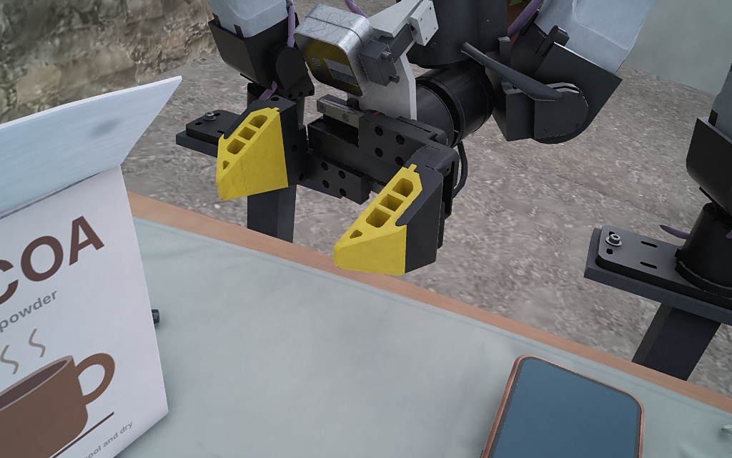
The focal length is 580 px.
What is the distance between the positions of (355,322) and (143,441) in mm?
168

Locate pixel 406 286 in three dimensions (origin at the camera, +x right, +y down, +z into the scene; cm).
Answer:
(3.4, 4.8, 48.3)

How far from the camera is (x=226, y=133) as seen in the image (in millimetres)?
373

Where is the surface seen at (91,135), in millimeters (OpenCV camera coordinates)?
(-101, -34, 214)

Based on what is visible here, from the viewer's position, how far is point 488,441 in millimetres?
316

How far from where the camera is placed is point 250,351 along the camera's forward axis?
401 mm

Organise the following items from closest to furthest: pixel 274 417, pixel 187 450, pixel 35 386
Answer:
pixel 35 386 → pixel 187 450 → pixel 274 417

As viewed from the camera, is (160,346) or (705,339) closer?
(160,346)

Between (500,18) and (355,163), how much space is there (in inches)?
5.35

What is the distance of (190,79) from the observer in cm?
201.9

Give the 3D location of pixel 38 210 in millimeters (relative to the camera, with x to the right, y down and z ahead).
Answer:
(-133, -8, 236)

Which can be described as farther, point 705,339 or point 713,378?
point 713,378

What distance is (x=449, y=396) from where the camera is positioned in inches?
15.30

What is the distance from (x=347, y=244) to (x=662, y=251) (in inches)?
15.15

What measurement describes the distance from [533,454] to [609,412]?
2.51 inches

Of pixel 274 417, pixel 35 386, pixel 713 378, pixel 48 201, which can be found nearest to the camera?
pixel 48 201

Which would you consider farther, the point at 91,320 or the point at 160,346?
the point at 160,346

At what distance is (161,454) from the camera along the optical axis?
0.327 meters

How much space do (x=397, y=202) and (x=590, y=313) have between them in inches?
49.42

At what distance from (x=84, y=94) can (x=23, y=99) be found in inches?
8.51

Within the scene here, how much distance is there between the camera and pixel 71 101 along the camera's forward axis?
1653mm

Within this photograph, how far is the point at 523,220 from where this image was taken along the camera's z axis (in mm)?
1728

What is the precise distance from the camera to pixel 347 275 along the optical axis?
1.597 feet
